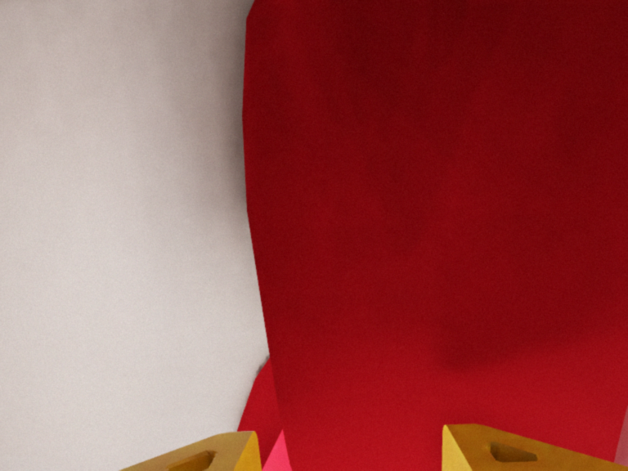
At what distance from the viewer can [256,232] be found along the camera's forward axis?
94mm

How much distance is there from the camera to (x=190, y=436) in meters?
0.160

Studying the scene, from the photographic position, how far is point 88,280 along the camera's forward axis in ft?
0.442

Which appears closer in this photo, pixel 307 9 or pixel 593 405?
pixel 307 9

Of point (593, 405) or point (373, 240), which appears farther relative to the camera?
point (593, 405)

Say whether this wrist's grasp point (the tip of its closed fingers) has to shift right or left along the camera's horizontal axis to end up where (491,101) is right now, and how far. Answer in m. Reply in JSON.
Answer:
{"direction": "right", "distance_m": 0.020}

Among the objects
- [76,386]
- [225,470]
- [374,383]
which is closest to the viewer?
[225,470]

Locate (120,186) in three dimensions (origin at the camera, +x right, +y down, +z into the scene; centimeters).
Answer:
(-3.9, -1.0, 12.7)

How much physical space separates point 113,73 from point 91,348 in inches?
2.47

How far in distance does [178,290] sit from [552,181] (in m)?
0.083

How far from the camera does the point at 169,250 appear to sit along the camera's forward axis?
136 millimetres

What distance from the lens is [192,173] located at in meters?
0.130

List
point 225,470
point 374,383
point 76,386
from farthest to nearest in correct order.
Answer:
point 76,386 → point 374,383 → point 225,470

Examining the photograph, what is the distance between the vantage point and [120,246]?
0.133 m

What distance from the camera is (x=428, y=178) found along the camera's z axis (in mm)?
93

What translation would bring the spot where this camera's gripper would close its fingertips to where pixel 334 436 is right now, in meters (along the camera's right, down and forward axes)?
(-0.001, 0.003, 0.018)

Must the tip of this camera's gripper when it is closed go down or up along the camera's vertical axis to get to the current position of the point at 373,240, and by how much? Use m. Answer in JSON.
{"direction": "up", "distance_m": 0.032}

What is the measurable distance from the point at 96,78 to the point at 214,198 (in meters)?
0.033

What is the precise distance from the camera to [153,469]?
0.079m

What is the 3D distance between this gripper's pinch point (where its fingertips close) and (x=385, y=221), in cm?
3.6

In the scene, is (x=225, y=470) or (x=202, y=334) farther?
(x=202, y=334)

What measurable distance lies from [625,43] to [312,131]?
46 millimetres

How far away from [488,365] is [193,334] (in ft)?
0.229

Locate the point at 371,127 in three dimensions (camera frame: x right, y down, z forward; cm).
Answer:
(0.8, -1.5, 8.8)

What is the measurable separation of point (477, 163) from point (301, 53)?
3.1cm

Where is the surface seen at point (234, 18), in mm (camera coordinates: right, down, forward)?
(-15, -41, 119)

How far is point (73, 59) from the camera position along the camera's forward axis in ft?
0.377
